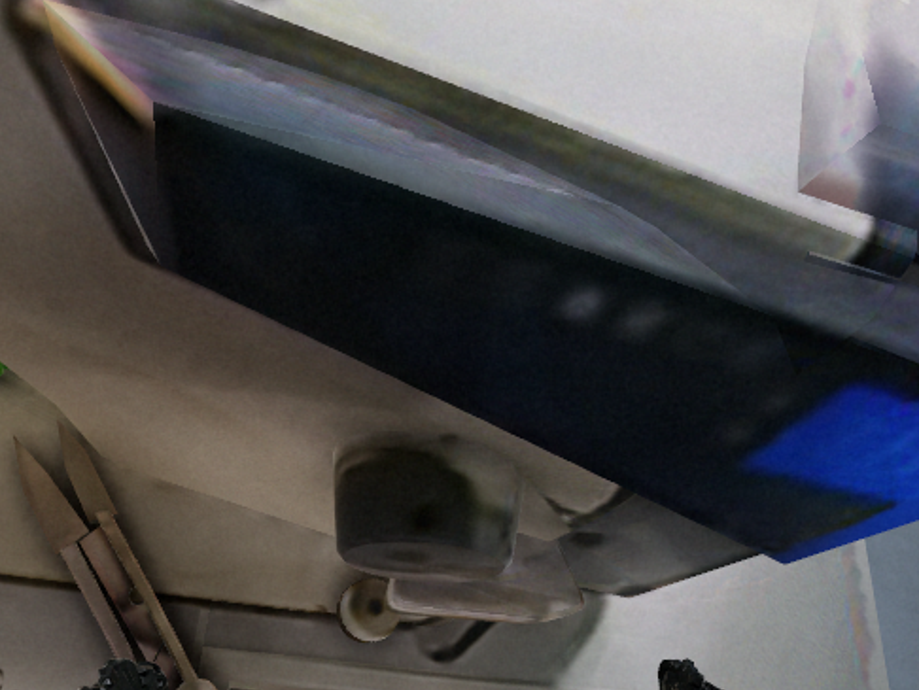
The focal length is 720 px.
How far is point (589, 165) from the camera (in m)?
0.11
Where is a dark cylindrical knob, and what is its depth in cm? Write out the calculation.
Position in the image: (454, 524)
Edges: (335, 506), (521, 506)
Size in pixels = 521 - 335 = 186 px
Real size ≈ 4.9 cm
Distance = focal length × real size / size in pixels = 720 × 4.9 / 186 = 19.0 cm
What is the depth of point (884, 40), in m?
0.13
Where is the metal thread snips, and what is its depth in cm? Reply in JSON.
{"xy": [131, 594], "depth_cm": 25.3}
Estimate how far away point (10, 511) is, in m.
0.26
